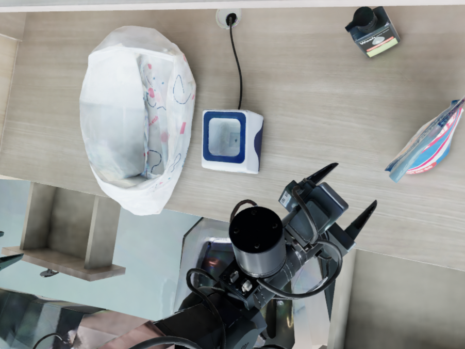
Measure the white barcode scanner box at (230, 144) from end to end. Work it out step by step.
Real span ≈ 11.1 cm
Edge pixels: (228, 171), (233, 109)
Apparent span = sqrt((233 - 228)^2 + (171 - 109)^2) = 62 px
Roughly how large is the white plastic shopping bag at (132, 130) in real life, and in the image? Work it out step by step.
Real span ≈ 35.6 cm
Edge pixels: (123, 208), (146, 27)
Apparent span = sqrt((146 - 123)^2 + (208 - 27)^2) = 182 px
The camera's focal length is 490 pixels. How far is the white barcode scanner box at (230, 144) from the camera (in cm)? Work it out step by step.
Depth = focal length * real span / apparent span = 490 * 11.1 / 62 = 87.7 cm
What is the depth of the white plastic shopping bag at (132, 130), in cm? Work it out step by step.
Depth = focal length * real span / apparent span = 490 * 35.6 / 182 = 95.8 cm
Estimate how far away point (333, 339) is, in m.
0.871
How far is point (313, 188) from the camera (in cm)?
53.3
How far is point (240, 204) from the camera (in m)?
0.579
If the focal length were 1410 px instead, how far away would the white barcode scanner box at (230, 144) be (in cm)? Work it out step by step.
Depth = focal length * real span / apparent span = 1410 * 11.1 / 62 = 252.4 cm
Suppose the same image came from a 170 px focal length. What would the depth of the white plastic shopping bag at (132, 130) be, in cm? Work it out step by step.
Depth = focal length * real span / apparent span = 170 * 35.6 / 182 = 33.3 cm
